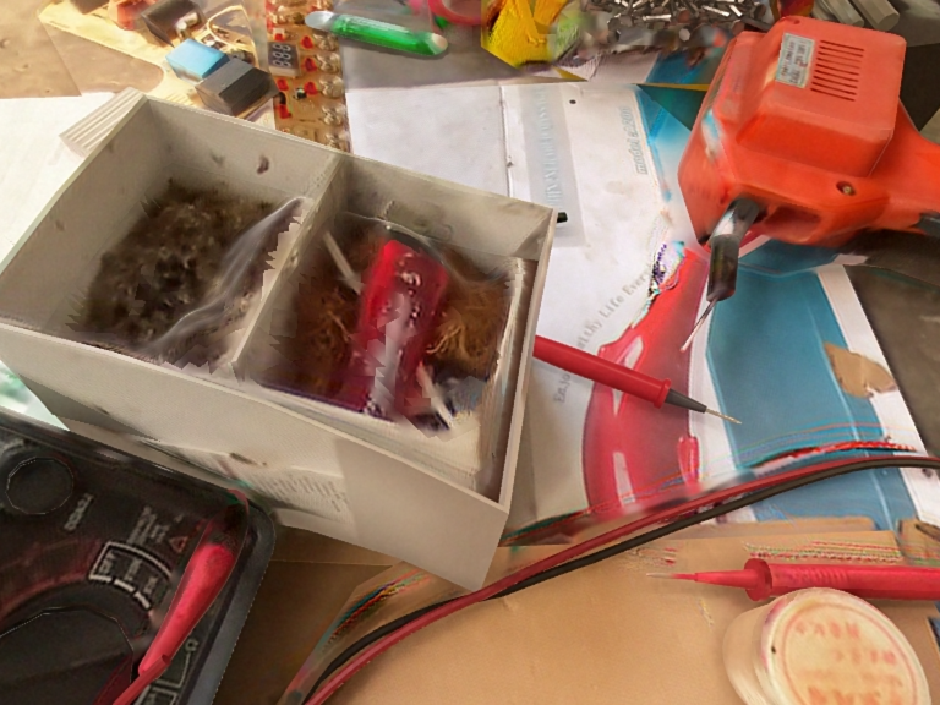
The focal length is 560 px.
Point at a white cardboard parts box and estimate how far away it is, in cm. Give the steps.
Location: (405, 344)
Endpoints: (24, 231), (524, 402)
Span in pixels = sqrt((524 - 24)^2 + (402 - 231)^2) = 528 px
True span: about 15.8 cm
Distance = focal length * true span / span in pixels = 560 * 15.8 / 528 = 16.8 cm
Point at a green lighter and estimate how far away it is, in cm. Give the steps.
Location: (326, 21)
Endpoints: (306, 16), (446, 48)
Span in pixels = sqrt((446 - 306)^2 + (48 - 16)^2) = 144 px
True span: about 10.8 cm
Distance = focal length * true span / span in pixels = 560 * 10.8 / 144 = 42.0 cm
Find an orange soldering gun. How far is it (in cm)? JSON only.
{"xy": [780, 136], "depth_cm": 24.7}
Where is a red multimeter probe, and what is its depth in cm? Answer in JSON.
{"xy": [555, 353], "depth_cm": 25.8}
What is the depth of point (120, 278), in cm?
18.9
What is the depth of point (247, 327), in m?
0.16
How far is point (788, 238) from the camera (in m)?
0.26
